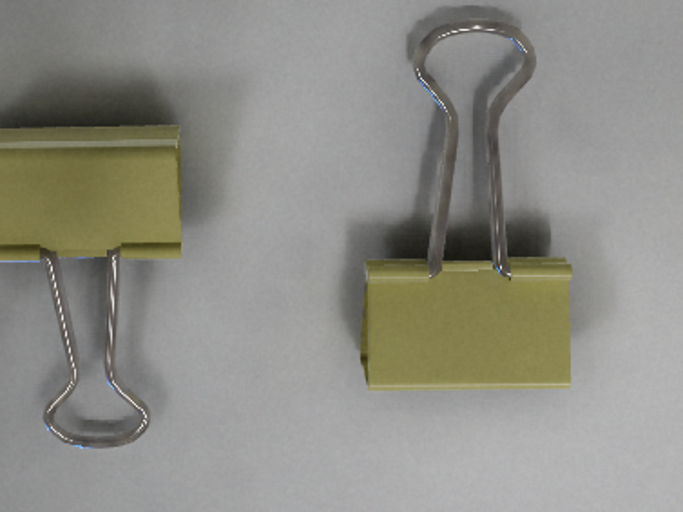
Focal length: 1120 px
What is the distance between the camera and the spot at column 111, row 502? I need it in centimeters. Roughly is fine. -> 16
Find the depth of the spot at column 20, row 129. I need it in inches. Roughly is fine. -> 5
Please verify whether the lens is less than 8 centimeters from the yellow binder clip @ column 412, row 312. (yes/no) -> No
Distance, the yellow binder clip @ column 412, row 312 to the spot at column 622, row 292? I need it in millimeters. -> 30
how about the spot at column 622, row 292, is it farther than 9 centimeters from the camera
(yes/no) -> Yes
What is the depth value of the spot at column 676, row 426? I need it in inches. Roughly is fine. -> 6
